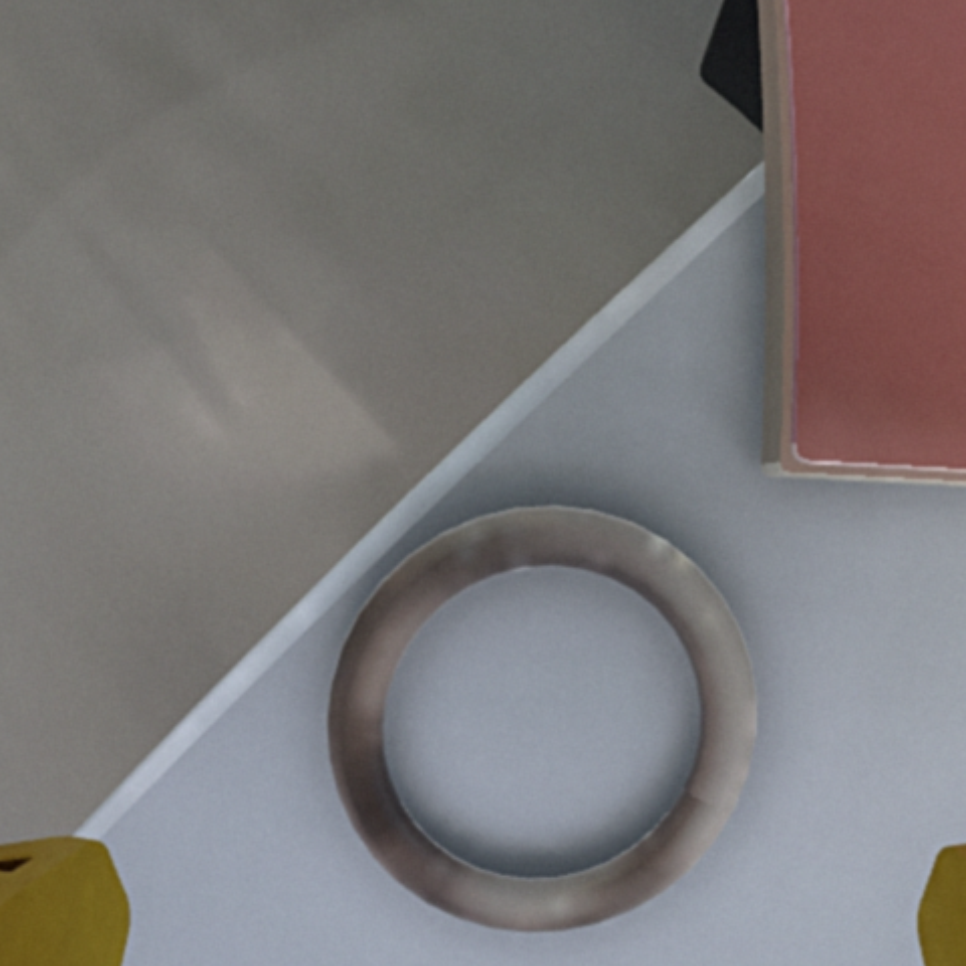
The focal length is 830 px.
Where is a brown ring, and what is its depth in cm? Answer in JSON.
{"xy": [393, 842], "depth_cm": 12.6}
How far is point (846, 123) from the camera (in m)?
0.125
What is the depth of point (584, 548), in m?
0.127
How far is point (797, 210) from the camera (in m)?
0.125
